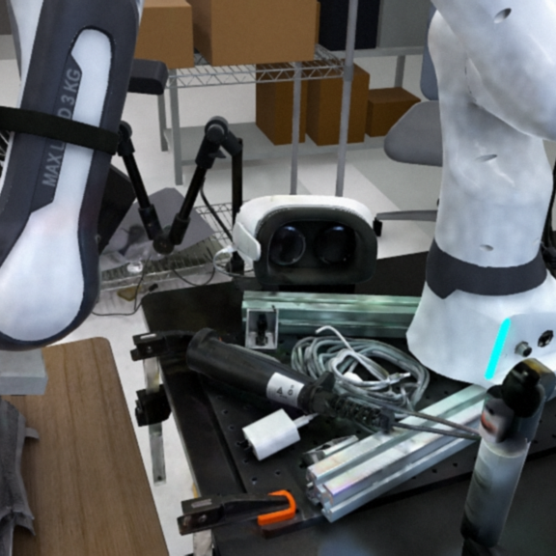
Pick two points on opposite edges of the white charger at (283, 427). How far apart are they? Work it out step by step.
Physical size ~ 7.6 cm
Edge pixels: (249, 445), (313, 413)
Apparent size = sqrt((313 - 249)**2 + (445 - 413)**2) = 72 px
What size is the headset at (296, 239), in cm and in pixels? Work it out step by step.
Physical size ~ 18.4 cm
Edge pixels: (232, 239), (377, 239)
Apparent size = 377 - 232 = 145 px
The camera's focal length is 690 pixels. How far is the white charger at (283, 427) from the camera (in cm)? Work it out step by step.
Distance = focal length * physical size / apparent size = 690 * 7.6 / 72 = 72.8 cm
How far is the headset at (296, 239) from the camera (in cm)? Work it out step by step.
Distance = focal length * physical size / apparent size = 690 * 18.4 / 145 = 87.6 cm
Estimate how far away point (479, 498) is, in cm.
49.6
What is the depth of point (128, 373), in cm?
192.0
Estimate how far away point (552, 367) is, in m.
0.773
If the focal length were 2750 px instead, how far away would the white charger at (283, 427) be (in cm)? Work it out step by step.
Distance = focal length * physical size / apparent size = 2750 * 7.6 / 72 = 290.3 cm
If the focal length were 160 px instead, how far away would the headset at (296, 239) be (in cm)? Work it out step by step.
Distance = focal length * physical size / apparent size = 160 * 18.4 / 145 = 20.3 cm
